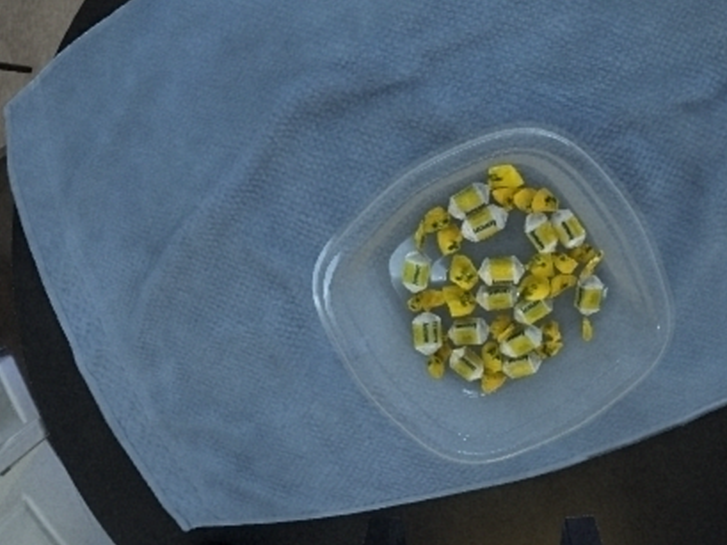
[request] Compute the depth of the sweet at <534, 288> in camera coordinates. Report lengths in centimetres. Return JSON.
[reply] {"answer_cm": 28.7}
[request] What is the depth value of the spot at pixel <96, 421> in centimetres? Return JSON.
[reply] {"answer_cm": 42.8}
[request] distance the sweet at <534, 288> and the spot at pixel <580, 503>
Report lengths in centimetres. Return JSON.
[reply] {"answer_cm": 19.2}
[request] Give me the depth of the spot at pixel <48, 229>. Report lengths in centimetres. Return JSON.
[reply] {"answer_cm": 37.0}
[request] I need to know if the spot at pixel <724, 432> is closer than 70 centimeters to the camera. Return JSON.
[reply] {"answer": true}
